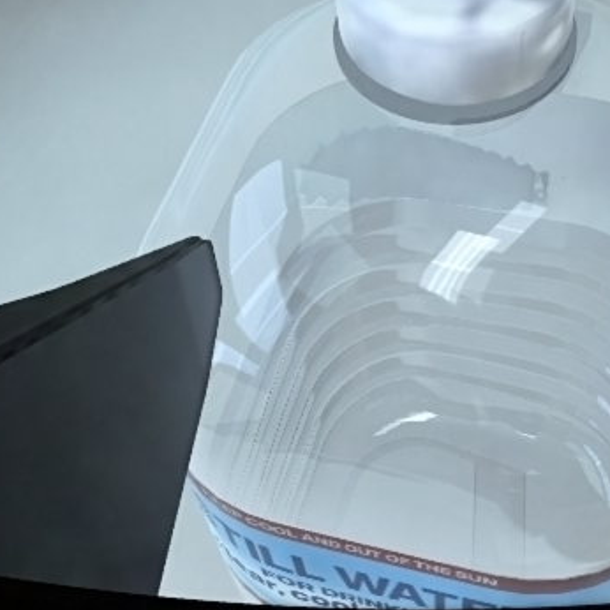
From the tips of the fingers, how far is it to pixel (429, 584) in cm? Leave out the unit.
12.0
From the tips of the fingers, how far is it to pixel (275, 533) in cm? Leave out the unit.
12.0
